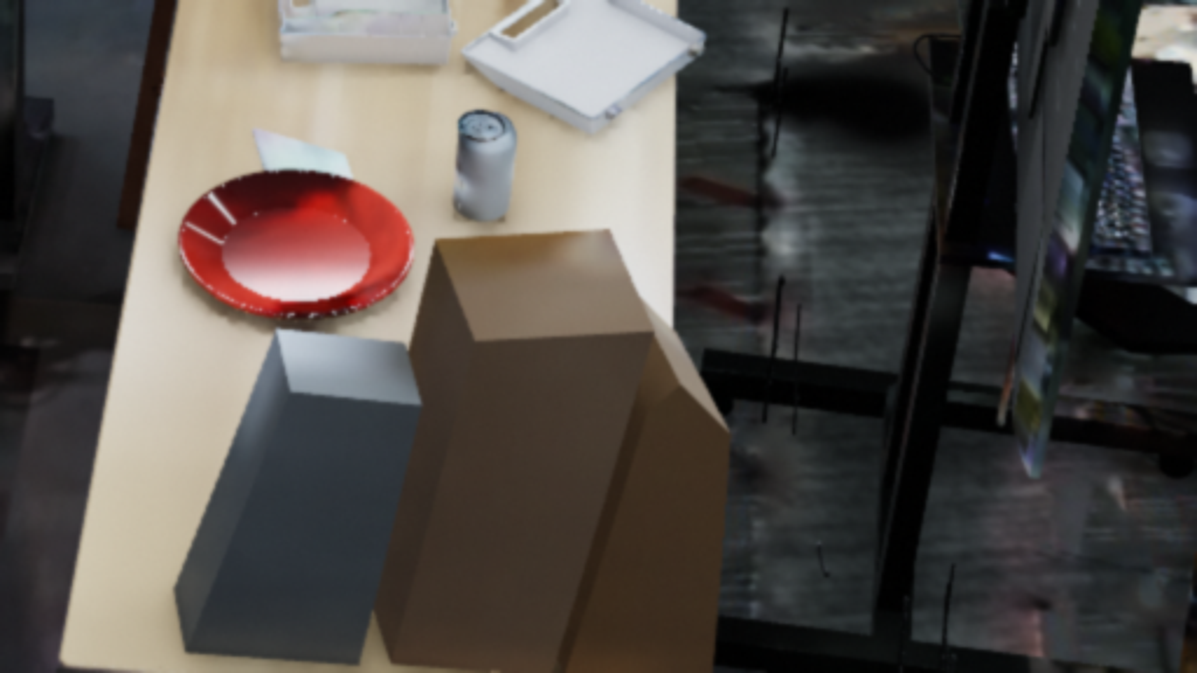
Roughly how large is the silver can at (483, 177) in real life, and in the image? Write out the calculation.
Real span ≈ 12.4 cm
Edges: (479, 221), (489, 112)
Apparent span = sqrt((489 - 479)^2 + (221 - 112)^2) = 109 px
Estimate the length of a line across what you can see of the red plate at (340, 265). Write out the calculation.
Real span ≈ 25.9 cm
Edges: (177, 244), (413, 244)
Apparent span = 413 - 177 = 236 px
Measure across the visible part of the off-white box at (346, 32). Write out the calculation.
Real span ≈ 20.9 cm
Edges: (280, 32), (457, 32)
Apparent span = 457 - 280 = 177 px
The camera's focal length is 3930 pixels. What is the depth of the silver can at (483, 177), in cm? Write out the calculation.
Depth = focal length * real span / apparent span = 3930 * 12.4 / 109 = 447.1 cm
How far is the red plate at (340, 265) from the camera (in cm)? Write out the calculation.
Depth = focal length * real span / apparent span = 3930 * 25.9 / 236 = 431.3 cm
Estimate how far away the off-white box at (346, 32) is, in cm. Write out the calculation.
Depth = focal length * real span / apparent span = 3930 * 20.9 / 177 = 464.1 cm
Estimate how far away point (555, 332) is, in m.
3.581
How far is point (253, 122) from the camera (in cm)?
450.1
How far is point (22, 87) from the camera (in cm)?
567.1
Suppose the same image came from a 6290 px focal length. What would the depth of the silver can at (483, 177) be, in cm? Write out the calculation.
Depth = focal length * real span / apparent span = 6290 * 12.4 / 109 = 715.6 cm
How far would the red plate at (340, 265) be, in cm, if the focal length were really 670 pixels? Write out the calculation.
Depth = focal length * real span / apparent span = 670 * 25.9 / 236 = 73.5 cm
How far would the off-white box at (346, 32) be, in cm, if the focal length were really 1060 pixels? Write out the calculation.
Depth = focal length * real span / apparent span = 1060 * 20.9 / 177 = 125.2 cm
